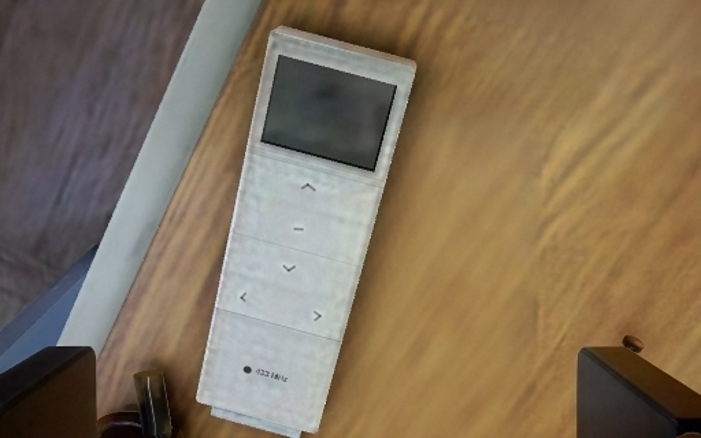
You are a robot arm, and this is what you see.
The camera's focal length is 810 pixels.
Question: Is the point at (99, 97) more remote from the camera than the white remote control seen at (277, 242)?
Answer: Yep.

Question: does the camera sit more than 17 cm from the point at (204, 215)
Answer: Yep.

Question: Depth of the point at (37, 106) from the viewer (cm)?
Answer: 104.2 cm.

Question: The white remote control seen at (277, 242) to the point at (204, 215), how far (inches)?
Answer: 1.2 in.

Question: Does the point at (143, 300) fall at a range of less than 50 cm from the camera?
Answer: Yep.

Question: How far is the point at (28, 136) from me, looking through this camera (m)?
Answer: 1.058 m.

